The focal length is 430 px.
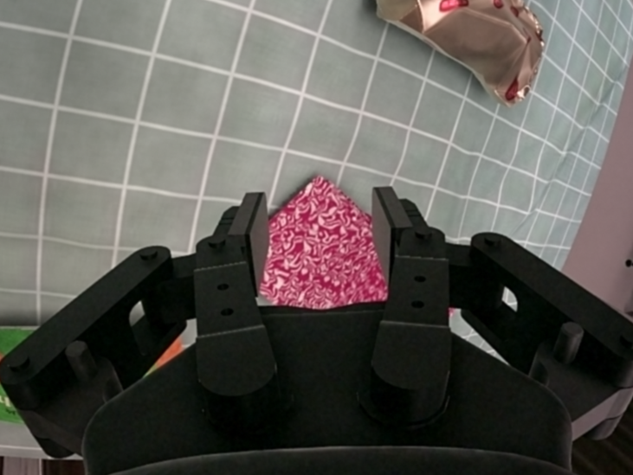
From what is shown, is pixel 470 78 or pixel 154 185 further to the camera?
pixel 470 78

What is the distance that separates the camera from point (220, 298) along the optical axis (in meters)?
0.084

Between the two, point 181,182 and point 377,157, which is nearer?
point 181,182

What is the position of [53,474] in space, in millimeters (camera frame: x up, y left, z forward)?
(-258, 277, 355)

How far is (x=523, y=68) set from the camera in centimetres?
29.0

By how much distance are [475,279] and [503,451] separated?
0.199ft

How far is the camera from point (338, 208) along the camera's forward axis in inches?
11.97

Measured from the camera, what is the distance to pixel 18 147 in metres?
0.195

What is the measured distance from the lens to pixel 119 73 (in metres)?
0.207

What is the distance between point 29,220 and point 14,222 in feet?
0.033

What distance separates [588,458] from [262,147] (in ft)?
2.132

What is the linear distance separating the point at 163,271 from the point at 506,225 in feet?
1.268

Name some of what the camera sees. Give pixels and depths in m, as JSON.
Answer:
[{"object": "gold foil bag", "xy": [444, 10], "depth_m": 0.230}, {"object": "pink patterned sheet", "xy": [339, 267], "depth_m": 0.328}]

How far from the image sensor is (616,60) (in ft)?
1.399

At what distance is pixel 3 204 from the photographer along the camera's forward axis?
0.665 ft

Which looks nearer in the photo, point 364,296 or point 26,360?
point 26,360

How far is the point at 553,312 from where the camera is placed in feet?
0.272

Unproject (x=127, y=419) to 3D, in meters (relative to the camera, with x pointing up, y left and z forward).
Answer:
(-0.030, 0.031, 0.063)
